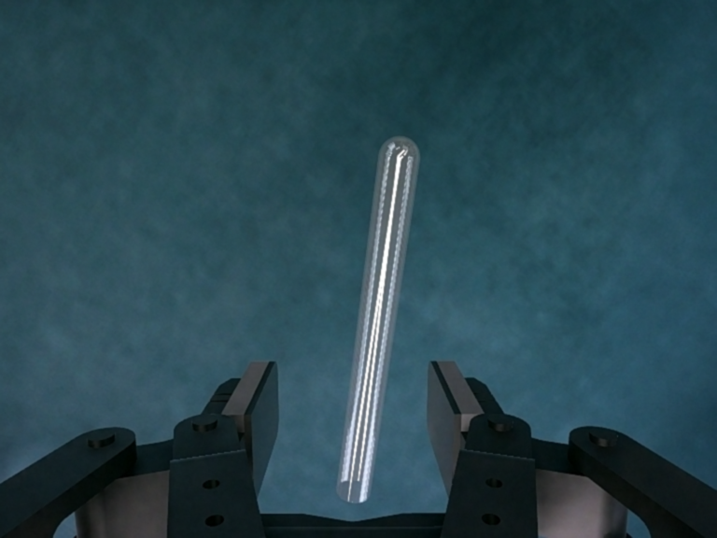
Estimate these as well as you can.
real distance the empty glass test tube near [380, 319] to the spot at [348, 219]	5.4 centimetres
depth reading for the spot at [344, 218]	28.2 centimetres
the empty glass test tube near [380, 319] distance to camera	27.6 centimetres
